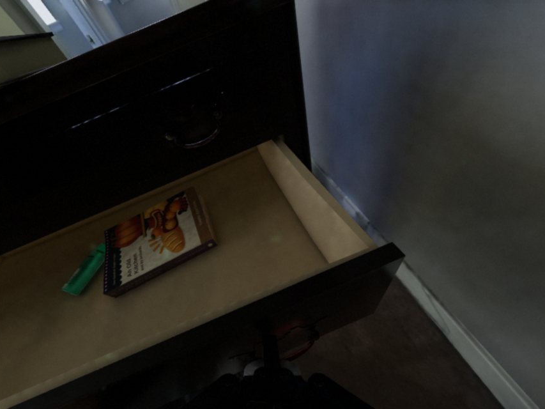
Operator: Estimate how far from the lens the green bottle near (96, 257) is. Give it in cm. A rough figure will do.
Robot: 37 cm
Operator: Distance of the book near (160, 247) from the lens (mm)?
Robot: 332 mm
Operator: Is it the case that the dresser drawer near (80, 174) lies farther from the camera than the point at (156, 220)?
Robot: No
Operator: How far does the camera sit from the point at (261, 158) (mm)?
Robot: 501 mm
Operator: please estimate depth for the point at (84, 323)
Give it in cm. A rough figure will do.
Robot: 30 cm
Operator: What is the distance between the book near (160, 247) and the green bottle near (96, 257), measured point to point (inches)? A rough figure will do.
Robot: 6 in
